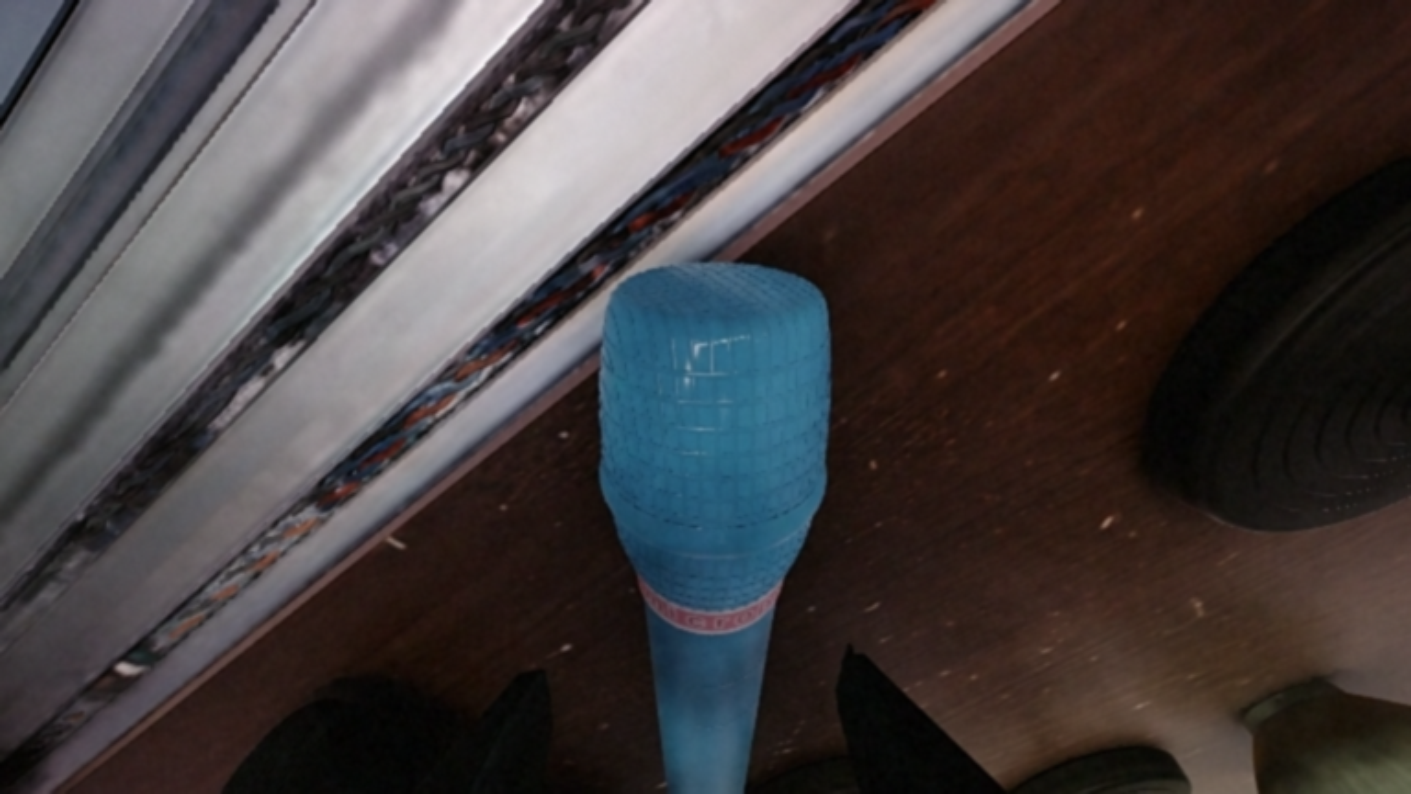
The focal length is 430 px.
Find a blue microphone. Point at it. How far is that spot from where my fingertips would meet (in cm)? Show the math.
Where the fingertips would meet: at (696, 689), depth ≈ 8.7 cm
Blue microphone: at (726, 535), depth ≈ 6.9 cm
Forward = object depth - fingertip depth = 6.9 - 8.7 = -1.8 cm
Right of the fingertips ≈ 0.5 cm
Down from the fingertips ≈ -3.7 cm
Straight-line distance = sqrt(forward^2 + right^2 + down^2) = sqrt((-1.8)^2 + 0.5^2 + (-3.7)^2) = 4.1 cm
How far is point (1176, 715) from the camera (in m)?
0.234
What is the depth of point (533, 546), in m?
0.128
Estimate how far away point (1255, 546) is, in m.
0.166
